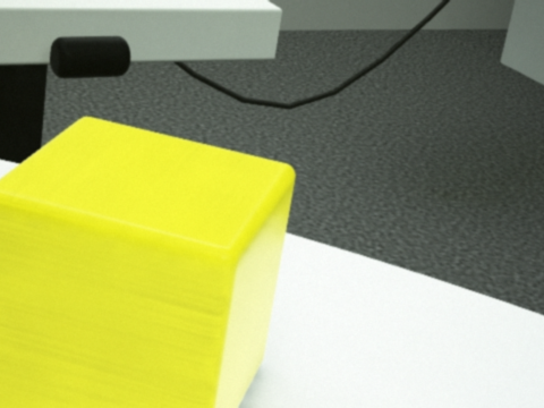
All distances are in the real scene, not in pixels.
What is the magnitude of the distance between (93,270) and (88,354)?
17 mm

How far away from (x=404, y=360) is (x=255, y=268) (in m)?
0.067

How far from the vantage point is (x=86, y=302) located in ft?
0.701

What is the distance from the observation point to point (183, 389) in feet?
0.706

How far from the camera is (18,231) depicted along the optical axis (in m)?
0.212

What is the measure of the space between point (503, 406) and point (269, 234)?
0.245ft

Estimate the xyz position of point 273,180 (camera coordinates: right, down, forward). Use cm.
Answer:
(0.0, -0.5, 23.6)

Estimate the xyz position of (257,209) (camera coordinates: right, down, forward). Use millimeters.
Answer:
(-3, 1, 223)

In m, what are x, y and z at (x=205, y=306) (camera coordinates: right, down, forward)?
(-0.012, 0.018, 0.208)

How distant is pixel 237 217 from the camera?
217 mm

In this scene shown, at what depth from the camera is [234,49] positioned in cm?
55.2

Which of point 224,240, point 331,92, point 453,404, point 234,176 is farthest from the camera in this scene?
point 331,92

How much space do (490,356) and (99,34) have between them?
286mm

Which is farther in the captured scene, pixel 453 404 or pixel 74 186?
pixel 453 404

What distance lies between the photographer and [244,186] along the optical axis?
9.10 inches

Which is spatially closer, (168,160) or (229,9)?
(168,160)

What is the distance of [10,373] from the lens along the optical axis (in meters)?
0.224

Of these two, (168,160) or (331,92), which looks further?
(331,92)

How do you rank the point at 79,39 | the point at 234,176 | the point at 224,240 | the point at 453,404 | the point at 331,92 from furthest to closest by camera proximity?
the point at 331,92, the point at 79,39, the point at 453,404, the point at 234,176, the point at 224,240

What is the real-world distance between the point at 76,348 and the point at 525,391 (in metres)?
0.111

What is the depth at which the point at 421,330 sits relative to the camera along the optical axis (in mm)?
292

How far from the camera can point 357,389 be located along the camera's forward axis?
0.862 ft

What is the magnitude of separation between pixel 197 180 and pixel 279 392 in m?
0.055
